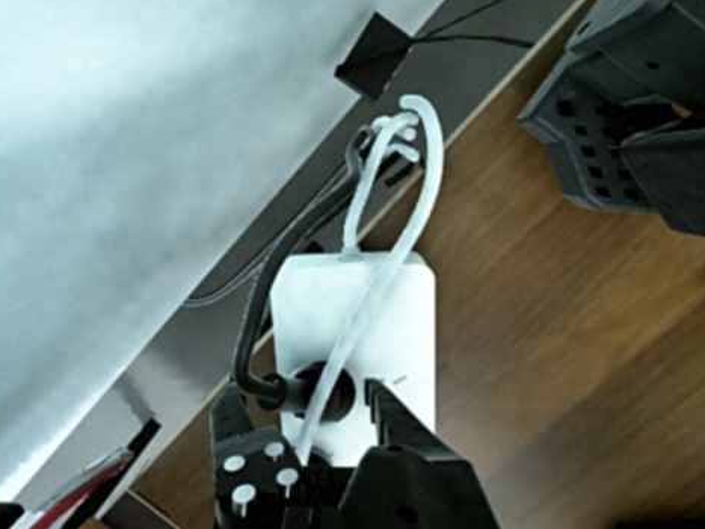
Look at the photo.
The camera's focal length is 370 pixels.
Compared with the spot at (666, 182), is the spot at (376, 501) farther from the camera? no
I wonder if the spot at (400, 348) is further away from the camera than the spot at (607, 419). no
Determine whether the spot at (556, 124) is located at a distance greater than 30 cm from the camera. no
